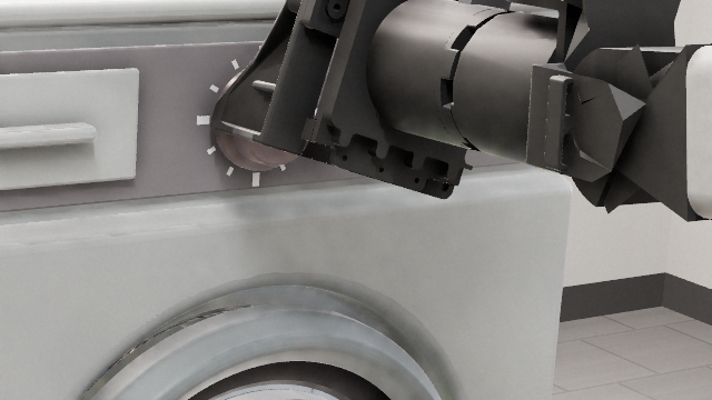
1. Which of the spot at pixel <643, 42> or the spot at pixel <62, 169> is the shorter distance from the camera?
spot at pixel <643, 42>
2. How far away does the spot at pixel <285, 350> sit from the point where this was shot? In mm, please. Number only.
841
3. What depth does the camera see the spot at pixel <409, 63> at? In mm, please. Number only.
725
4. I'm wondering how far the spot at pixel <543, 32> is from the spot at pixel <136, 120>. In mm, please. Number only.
210
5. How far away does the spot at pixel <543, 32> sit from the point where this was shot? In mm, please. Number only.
680
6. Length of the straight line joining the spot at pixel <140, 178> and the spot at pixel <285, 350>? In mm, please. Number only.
103
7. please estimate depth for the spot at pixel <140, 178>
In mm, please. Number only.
821
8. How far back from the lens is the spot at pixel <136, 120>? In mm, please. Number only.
808
